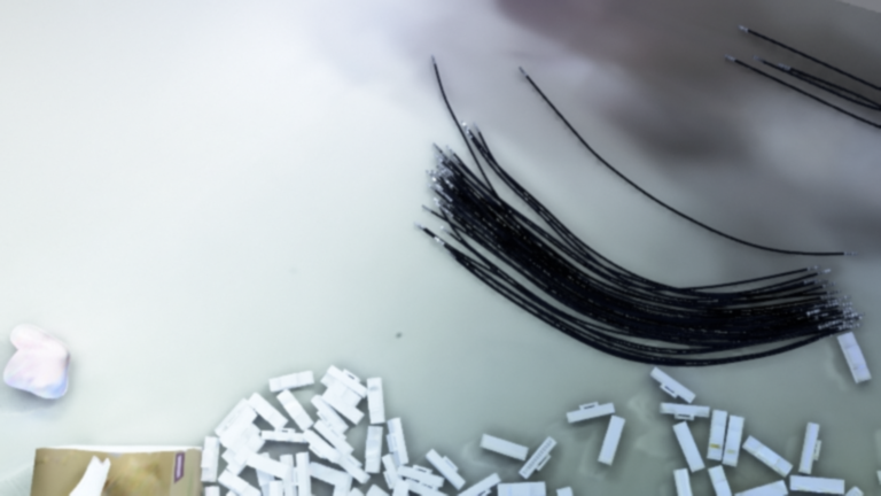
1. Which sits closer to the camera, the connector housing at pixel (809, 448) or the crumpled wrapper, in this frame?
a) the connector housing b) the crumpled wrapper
a)
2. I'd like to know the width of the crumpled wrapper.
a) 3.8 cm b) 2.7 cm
a)
